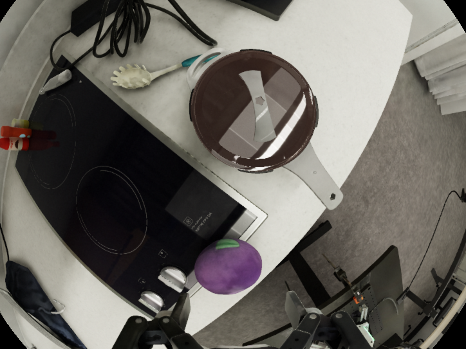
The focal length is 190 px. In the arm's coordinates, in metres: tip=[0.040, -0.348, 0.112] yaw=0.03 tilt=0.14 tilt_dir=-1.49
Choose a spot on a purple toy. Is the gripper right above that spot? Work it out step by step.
Purple toy: at (229, 275)
Going straight down, the gripper lands at: (236, 277)
Offset right in the picture ≈ -0.007 m
Offset up in the picture ≈ 0.002 m
Picture right, in the arm's axes = (cos(yaw), sin(yaw)) = (cos(0.03), sin(0.03)) = (1.000, 0.030)
Picture up, in the arm's axes = (-sin(yaw), cos(yaw)) = (-0.030, 1.000)
Move = offset right × picture right + offset up × picture up = -0.007 × (1.000, 0.030) + 0.002 × (-0.030, 1.000) = (-0.007, 0.002) m
New position = tip + move = (0.040, -0.348) + (-0.007, 0.002) = (0.033, -0.346) m
Distance to move = √((-0.007)² + 0.002²) = 0.007 m
Lined up (within 0.02 m)? 0.007 < 0.02, so yes
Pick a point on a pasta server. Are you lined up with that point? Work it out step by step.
Pasta server: at (139, 76)
Going straight down, the gripper lands at: (236, 277)
Offset right in the picture ≈ -0.136 m
Offset up in the picture ≈ 0.245 m
Picture right, in the arm's axes = (cos(yaw), sin(yaw)) = (cos(0.03), sin(0.03)) = (1.000, 0.030)
Picture up, in the arm's axes = (-sin(yaw), cos(yaw)) = (-0.030, 1.000)
Move = offset right × picture right + offset up × picture up = -0.136 × (1.000, 0.030) + 0.245 × (-0.030, 1.000) = (-0.143, 0.241) m
New position = tip + move = (0.040, -0.348) + (-0.143, 0.241) = (-0.103, -0.107) m
Distance to move = √((-0.143)² + 0.241²) = 0.280 m
Lined up (within 0.02 m)? 0.280 ≥ 0.02, so no
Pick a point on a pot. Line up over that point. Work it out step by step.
Pot: at (324, 189)
Going straight down, the gripper lands at: (236, 277)
Offset right in the picture ≈ 0.086 m
Offset up in the picture ≈ 0.096 m
Picture right, in the arm's axes = (cos(yaw), sin(yaw)) = (cos(0.03), sin(0.03)) = (1.000, 0.030)
Picture up, in the arm's axes = (-sin(yaw), cos(yaw)) = (-0.030, 1.000)
Move = offset right × picture right + offset up × picture up = 0.086 × (1.000, 0.030) + 0.096 × (-0.030, 1.000) = (0.083, 0.099) m
New position = tip + move = (0.040, -0.348) + (0.083, 0.099) = (0.123, -0.249) m
Distance to move = √(0.083² + 0.099²) = 0.129 m
Already lined up (within 0.02 m)? 0.129 ≥ 0.02, so no
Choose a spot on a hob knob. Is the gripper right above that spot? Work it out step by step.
Hob knob: at (177, 281)
Going straight down, the gripper lands at: (236, 277)
Offset right in the picture ≈ -0.084 m
Offset up in the picture ≈ -0.054 m
Picture right, in the arm's axes = (cos(yaw), sin(yaw)) = (cos(0.03), sin(0.03)) = (1.000, 0.030)
Picture up, in the arm's axes = (-sin(yaw), cos(yaw)) = (-0.030, 1.000)
Move = offset right × picture right + offset up × picture up = -0.084 × (1.000, 0.030) + (-0.054) × (-0.030, 1.000) = (-0.082, -0.057) m
New position = tip + move = (0.040, -0.348) + (-0.082, -0.057) = (-0.042, -0.405) m
Distance to move = √((-0.082)² + (-0.057)²) = 0.100 m
Lined up (within 0.02 m)? 0.100 ≥ 0.02, so no
